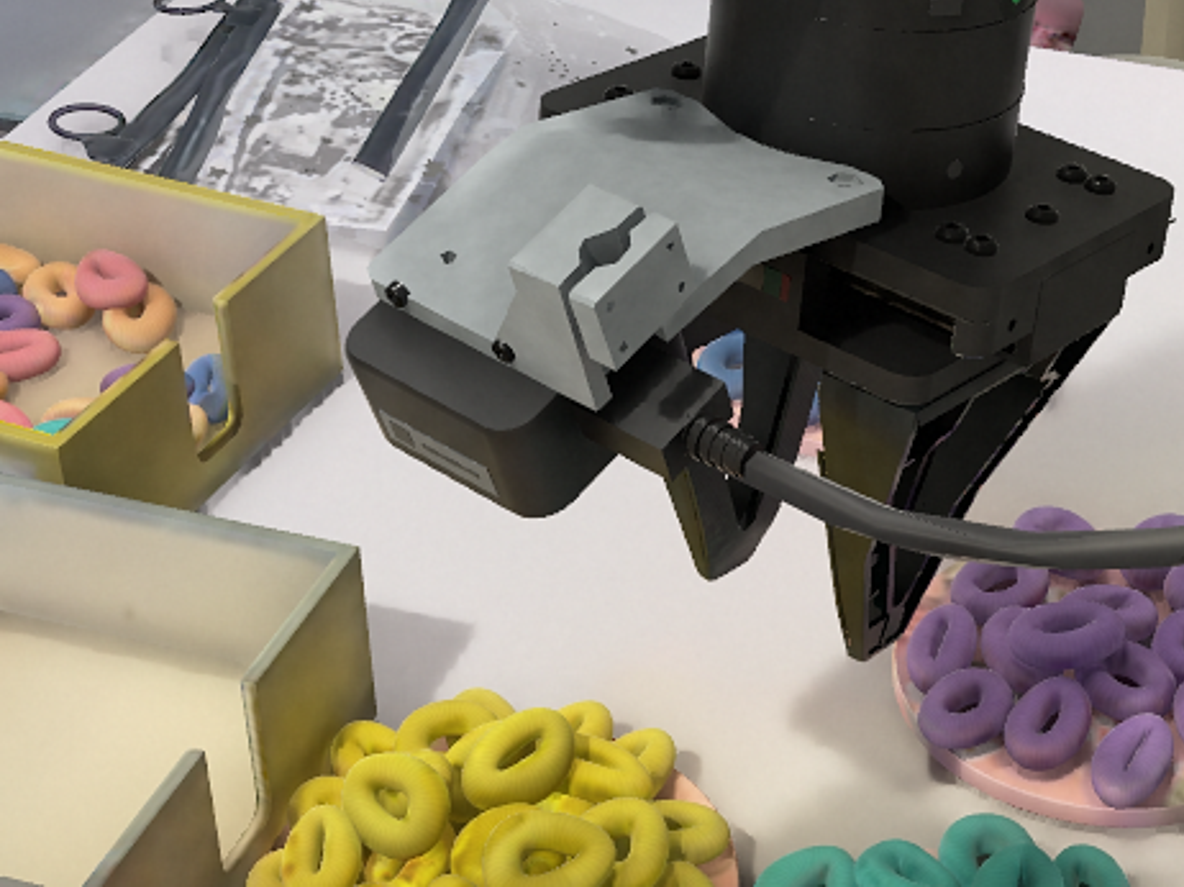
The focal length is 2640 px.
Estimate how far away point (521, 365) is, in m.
0.41
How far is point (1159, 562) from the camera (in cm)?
37.8
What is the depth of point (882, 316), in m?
0.46
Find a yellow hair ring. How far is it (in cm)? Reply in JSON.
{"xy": [331, 821], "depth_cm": 53.4}
